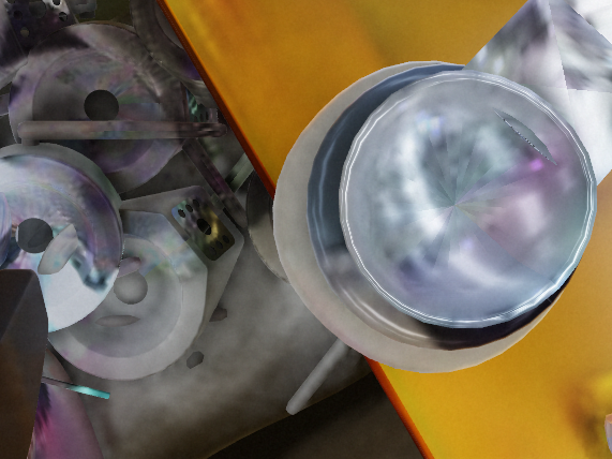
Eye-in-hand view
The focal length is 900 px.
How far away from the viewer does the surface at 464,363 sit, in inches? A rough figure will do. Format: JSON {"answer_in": 8}
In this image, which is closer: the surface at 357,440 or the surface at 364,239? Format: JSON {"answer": "surface at 364,239"}
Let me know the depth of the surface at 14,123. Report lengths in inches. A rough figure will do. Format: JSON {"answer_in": 24}
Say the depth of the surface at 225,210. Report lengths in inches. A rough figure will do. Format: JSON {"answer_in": 27}
